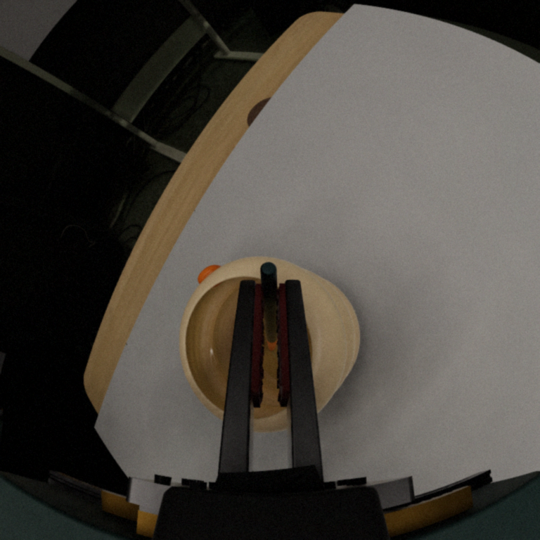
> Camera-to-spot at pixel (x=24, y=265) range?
About 846 mm.
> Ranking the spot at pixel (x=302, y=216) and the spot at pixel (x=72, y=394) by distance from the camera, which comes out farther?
The spot at pixel (x=72, y=394).
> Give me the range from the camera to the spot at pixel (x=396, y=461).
About 168 mm.
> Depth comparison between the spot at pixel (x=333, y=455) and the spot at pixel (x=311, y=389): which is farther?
The spot at pixel (x=333, y=455).
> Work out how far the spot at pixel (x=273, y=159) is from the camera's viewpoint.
About 260 mm.
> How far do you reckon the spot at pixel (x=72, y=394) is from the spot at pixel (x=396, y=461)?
About 1510 mm.
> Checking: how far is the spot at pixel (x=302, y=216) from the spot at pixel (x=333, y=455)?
About 216 mm.
